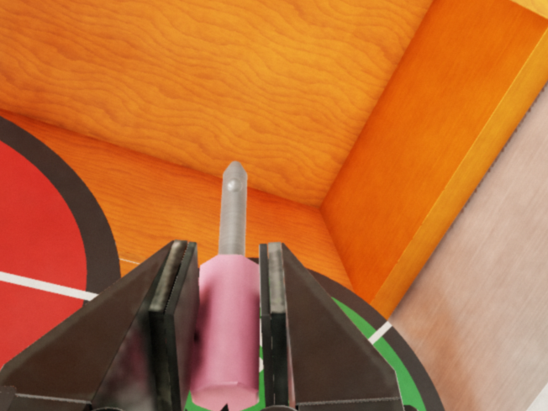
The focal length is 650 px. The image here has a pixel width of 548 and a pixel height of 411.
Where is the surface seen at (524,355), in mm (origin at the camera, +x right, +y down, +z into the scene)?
(109, 65, 280)

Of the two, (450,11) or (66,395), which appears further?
(450,11)

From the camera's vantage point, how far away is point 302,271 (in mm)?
118

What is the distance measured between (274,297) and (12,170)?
0.442ft

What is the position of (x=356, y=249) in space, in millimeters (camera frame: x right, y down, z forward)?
(52, 27, 404)

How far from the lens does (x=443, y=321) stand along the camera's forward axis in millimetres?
336

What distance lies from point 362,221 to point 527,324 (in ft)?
0.464

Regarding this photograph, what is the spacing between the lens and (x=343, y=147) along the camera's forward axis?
44.9 cm

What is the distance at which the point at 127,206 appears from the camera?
362 millimetres

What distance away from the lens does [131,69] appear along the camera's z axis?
1.299 feet

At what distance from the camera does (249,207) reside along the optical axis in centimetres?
42.6

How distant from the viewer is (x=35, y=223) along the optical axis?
20.4cm

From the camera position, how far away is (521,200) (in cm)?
30.9

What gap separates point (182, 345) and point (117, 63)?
30.7 centimetres

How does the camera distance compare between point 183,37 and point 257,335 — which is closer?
point 257,335

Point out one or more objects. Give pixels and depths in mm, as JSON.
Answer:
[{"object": "locking pin", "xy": [238, 318], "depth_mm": 127}]

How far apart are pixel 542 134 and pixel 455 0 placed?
11.4cm

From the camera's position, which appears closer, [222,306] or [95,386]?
[95,386]
